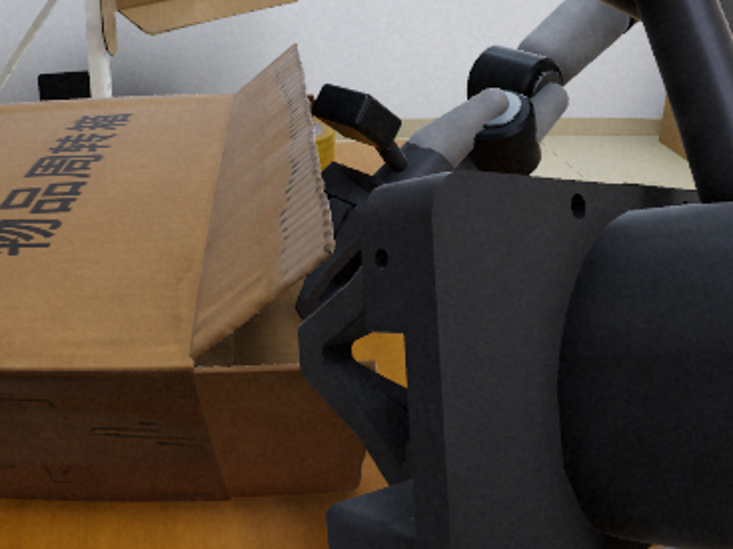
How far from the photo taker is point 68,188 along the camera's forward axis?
33.8 centimetres

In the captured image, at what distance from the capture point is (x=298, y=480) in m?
0.305

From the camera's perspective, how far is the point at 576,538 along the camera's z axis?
9.5cm

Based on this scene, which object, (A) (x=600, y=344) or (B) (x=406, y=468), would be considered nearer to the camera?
(A) (x=600, y=344)

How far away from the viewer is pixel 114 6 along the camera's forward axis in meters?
1.121

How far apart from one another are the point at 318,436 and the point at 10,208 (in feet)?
0.627

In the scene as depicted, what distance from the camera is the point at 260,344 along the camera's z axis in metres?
0.431

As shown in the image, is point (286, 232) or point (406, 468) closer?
point (406, 468)

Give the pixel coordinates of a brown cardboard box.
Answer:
(84, 368)

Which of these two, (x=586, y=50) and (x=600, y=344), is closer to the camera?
(x=600, y=344)

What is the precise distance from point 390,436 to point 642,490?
0.223ft

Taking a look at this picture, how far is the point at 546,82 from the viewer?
506 mm

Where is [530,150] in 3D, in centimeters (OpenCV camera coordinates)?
(11.9, -9.0, 48.6)

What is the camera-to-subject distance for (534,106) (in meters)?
0.492

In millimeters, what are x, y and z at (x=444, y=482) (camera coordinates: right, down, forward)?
(9, 24, 78)

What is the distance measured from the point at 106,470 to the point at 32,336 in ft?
0.286

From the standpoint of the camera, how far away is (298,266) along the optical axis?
213 millimetres

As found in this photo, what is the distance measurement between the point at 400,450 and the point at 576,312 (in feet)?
0.198
